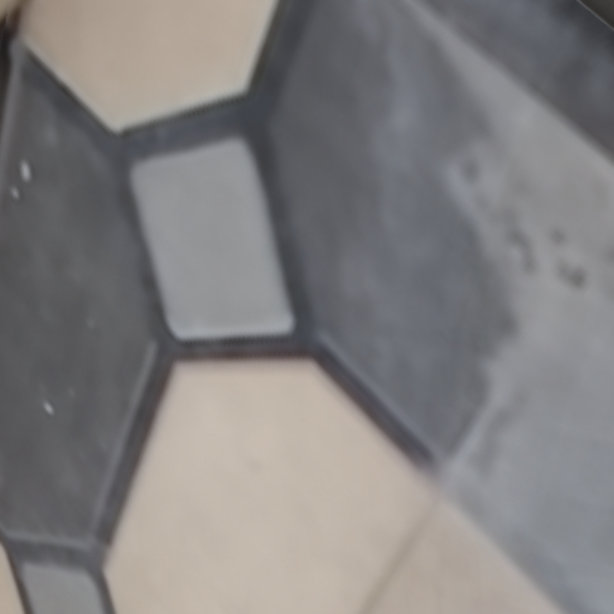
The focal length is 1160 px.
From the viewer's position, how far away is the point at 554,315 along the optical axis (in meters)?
0.190

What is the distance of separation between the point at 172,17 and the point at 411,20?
62 millimetres

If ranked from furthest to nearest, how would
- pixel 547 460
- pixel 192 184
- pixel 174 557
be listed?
pixel 174 557 > pixel 192 184 > pixel 547 460

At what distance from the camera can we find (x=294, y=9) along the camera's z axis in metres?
0.213

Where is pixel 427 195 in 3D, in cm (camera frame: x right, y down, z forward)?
(2.1, -1.9, 20.3)

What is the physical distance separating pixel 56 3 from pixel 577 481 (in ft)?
0.509

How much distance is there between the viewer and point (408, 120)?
0.202 meters

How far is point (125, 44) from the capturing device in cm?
25.0

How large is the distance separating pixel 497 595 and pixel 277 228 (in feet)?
0.273

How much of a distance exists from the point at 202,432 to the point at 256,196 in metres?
0.064

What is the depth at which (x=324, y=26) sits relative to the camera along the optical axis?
0.209m

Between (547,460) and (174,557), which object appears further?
(174,557)

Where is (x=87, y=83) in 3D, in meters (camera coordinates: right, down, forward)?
(-0.049, -0.050, 0.263)

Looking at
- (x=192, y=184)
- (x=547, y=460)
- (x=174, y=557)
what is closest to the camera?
(x=547, y=460)

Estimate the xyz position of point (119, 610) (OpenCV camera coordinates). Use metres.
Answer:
(-0.052, 0.083, 0.320)

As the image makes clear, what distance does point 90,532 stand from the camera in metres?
0.320

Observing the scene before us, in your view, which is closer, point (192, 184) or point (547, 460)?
point (547, 460)

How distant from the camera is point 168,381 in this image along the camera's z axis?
0.274 meters

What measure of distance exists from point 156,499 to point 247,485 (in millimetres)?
38

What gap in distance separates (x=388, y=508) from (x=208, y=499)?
0.059 meters

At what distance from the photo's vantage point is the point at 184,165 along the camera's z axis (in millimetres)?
248

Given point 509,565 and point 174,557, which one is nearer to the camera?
point 509,565

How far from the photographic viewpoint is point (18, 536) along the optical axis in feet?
1.148
